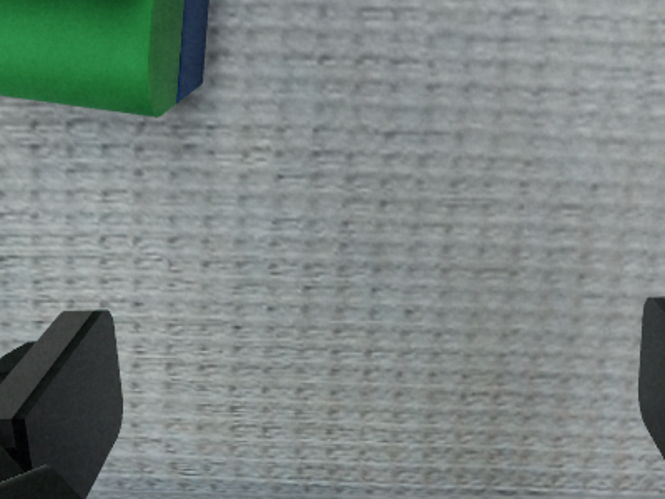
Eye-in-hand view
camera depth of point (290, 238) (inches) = 12.1
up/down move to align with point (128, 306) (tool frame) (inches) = down: 2.3
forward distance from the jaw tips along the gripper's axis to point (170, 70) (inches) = 4.1
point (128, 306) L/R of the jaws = left
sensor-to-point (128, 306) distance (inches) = 12.4
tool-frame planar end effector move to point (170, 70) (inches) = left: 2.2, up: 1.3
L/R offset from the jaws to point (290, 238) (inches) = left: 1.2
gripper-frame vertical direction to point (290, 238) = down
